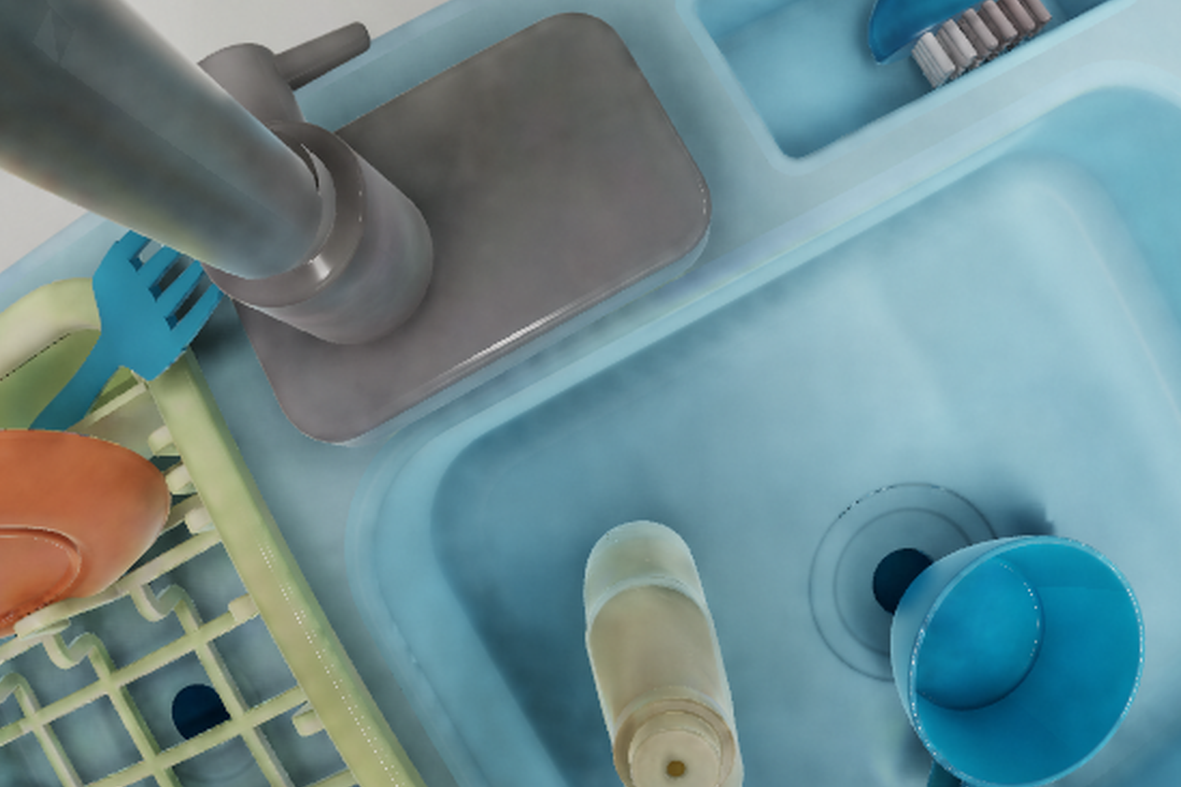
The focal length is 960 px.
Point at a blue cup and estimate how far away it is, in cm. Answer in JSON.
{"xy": [997, 635], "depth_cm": 22.5}
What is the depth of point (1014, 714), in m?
0.214
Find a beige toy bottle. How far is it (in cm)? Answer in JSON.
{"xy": [655, 659], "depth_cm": 15.0}
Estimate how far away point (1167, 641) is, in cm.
22.7
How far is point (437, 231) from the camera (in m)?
0.159
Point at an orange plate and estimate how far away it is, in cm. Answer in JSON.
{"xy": [52, 499], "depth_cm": 14.9}
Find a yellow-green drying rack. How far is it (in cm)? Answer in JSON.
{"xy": [166, 416], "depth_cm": 16.3}
